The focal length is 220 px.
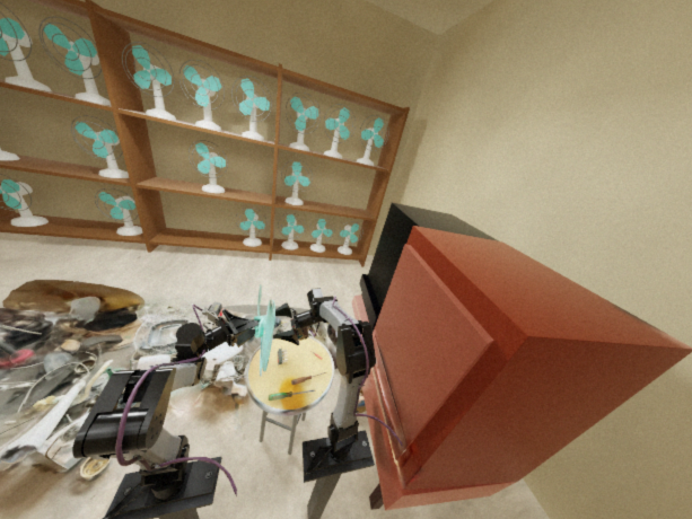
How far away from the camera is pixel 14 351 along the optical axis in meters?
1.23

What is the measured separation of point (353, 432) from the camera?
642mm

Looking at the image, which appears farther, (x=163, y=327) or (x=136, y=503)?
(x=163, y=327)

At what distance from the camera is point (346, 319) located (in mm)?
610

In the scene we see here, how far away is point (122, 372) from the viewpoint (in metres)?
0.40

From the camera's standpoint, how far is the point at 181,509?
0.53 meters

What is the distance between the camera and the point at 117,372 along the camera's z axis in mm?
396

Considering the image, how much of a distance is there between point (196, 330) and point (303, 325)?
1.074ft

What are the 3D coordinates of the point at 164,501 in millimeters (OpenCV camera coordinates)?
(-453, 609, 526)

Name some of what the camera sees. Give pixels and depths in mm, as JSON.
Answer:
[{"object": "teal fan blade", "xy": [265, 332], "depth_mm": 671}, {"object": "white fan stand pole", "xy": [18, 450], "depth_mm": 871}]

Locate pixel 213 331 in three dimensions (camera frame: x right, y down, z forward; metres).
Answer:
(-0.419, 0.235, 0.683)

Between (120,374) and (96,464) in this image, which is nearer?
(120,374)

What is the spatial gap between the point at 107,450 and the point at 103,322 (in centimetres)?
176.7

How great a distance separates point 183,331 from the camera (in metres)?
0.59

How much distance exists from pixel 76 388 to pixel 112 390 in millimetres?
1318

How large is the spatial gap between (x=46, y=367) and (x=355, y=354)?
1.87m

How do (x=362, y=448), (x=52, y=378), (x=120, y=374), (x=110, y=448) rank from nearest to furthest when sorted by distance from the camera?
(x=110, y=448) → (x=120, y=374) → (x=362, y=448) → (x=52, y=378)

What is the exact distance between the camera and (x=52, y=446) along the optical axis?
36.42 inches
